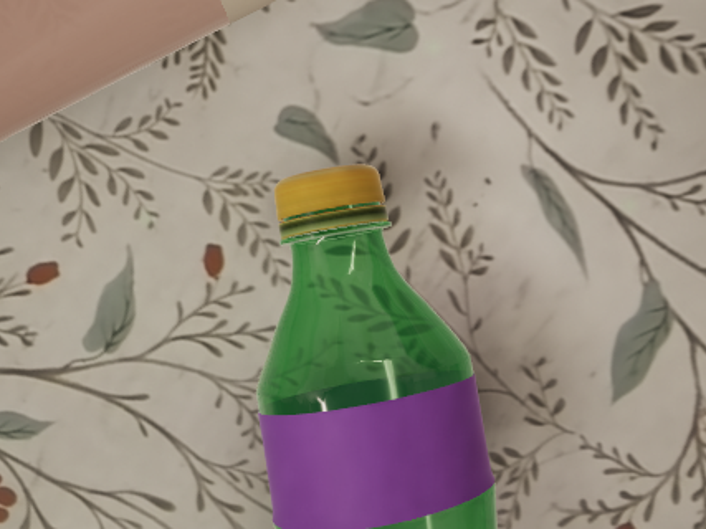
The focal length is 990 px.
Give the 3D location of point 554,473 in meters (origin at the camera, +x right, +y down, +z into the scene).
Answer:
(0.063, 0.065, 0.308)

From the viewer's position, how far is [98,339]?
11.71 inches

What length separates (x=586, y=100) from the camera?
1.021ft

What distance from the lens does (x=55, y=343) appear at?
0.973 ft

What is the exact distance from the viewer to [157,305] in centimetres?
29.9

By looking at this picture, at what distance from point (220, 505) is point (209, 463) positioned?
13 mm

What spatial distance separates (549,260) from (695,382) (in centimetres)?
6.1

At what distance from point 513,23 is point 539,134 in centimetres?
3.6

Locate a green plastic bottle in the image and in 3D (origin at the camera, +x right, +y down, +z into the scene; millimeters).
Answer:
(357, 381), at (1, 29, 244)

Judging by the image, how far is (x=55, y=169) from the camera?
0.975 feet

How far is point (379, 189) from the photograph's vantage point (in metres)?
0.268

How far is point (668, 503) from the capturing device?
311mm

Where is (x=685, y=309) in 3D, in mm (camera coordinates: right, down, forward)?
(106, 14, 313)

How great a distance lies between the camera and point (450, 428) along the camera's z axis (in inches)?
9.90

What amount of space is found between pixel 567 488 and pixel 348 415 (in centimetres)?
10.1
